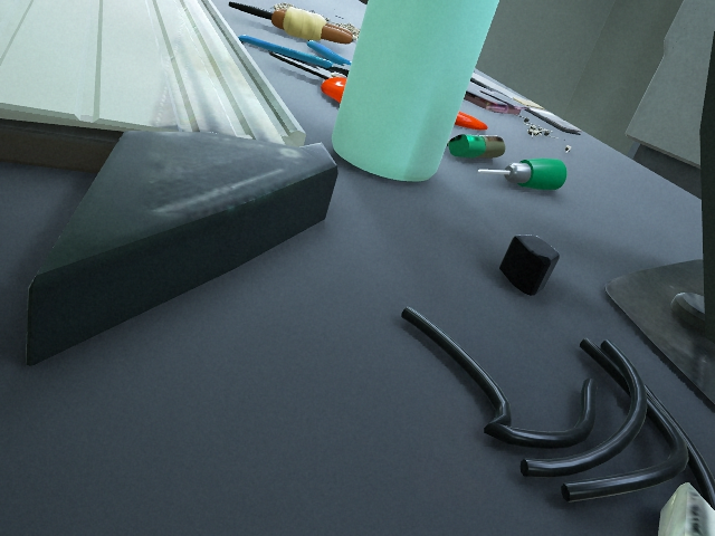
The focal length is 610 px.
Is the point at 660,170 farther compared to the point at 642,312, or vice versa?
the point at 660,170

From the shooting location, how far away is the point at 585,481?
0.470 feet

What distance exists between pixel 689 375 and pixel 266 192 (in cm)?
15.9

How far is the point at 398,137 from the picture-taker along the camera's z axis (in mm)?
295

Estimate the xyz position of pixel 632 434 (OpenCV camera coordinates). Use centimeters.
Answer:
(7.2, 4.4, 15.9)

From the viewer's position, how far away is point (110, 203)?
157 millimetres

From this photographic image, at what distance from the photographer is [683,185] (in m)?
0.82

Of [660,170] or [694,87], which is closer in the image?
[694,87]

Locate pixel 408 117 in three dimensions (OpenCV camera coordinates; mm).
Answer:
(24, -72, 290)

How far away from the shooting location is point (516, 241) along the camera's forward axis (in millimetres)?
241

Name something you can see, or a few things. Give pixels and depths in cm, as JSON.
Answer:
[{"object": "dark triangular wedge", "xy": [169, 190], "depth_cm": 17.4}, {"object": "teal water bottle", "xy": [404, 134], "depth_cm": 29.4}]

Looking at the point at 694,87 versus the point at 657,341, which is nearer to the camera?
the point at 657,341

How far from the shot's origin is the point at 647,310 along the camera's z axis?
0.25 meters

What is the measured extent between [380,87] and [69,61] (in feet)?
0.45

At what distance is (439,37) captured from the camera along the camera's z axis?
0.27 meters

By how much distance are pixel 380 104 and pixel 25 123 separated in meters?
0.15

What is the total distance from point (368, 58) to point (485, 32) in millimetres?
57

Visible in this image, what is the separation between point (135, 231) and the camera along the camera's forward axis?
149mm
